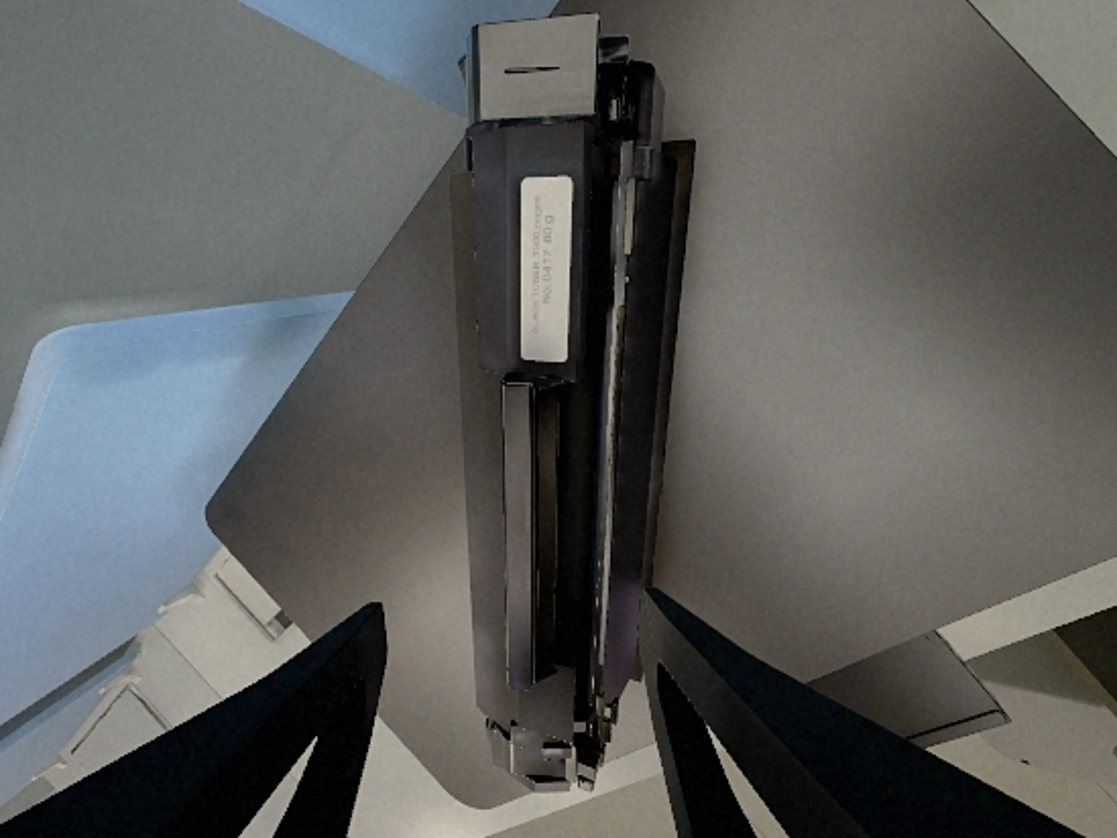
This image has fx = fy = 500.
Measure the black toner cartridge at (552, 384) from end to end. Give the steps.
Actual size: about 25.7 cm
Edge pixels: (518, 782), (585, 12)
Size in the image = sqrt((585 - 518)^2 + (782 - 12)^2) = 773 px
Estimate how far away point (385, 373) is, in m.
0.245
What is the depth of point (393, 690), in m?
0.315
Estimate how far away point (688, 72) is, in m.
0.167
